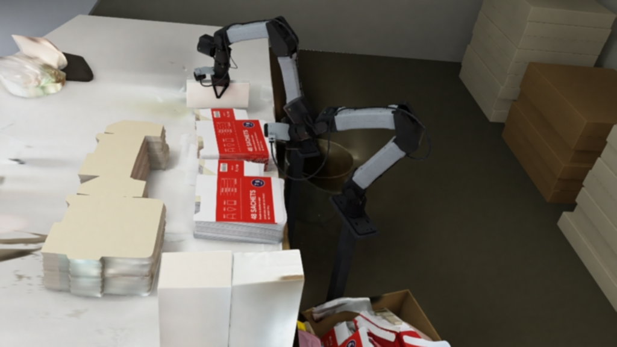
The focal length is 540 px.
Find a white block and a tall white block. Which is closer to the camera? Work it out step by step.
White block: pixel (197, 91), depth ~ 209.5 cm
Tall white block: pixel (179, 287), depth ~ 110.3 cm
Depths: 110.3 < 209.5
Closer to the camera: tall white block
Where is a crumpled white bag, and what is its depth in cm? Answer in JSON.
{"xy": [37, 44], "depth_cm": 228.8}
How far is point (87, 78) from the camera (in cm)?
225.9
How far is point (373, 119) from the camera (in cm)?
153.2
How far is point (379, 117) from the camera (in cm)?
152.1
